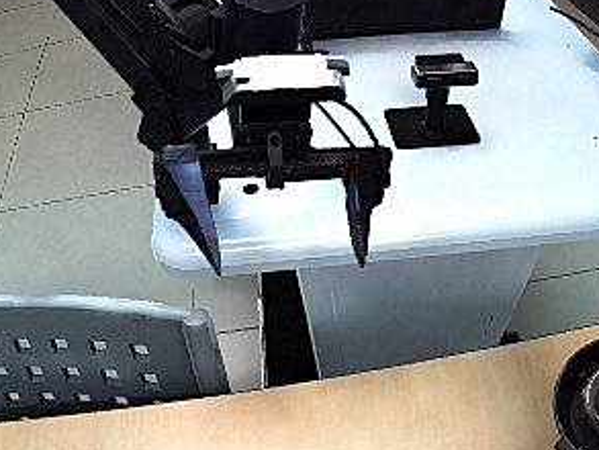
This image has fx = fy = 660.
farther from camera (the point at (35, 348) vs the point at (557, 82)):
point at (557, 82)
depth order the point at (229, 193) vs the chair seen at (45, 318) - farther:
point at (229, 193)
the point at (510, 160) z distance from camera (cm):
76.6
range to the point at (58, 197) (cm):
190.8
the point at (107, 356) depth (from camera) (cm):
52.2
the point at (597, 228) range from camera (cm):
71.0
